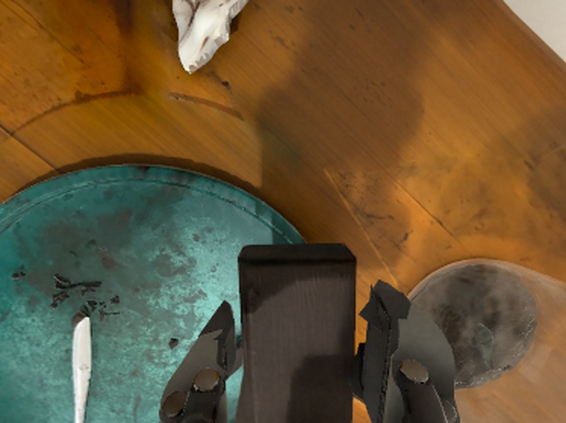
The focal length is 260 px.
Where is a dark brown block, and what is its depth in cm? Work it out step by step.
Position in the image: (297, 318)
Opposite edges: (242, 337), (355, 340)
Size in pixels = √((355 − 242)² + (340 − 337)²) = 113 px
Physical size ≈ 5.7 cm
Depth = focal length × physical size / size in pixels = 260 × 5.7 / 113 = 13.1 cm
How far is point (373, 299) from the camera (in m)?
0.11
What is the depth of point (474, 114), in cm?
19.5
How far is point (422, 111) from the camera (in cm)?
19.3
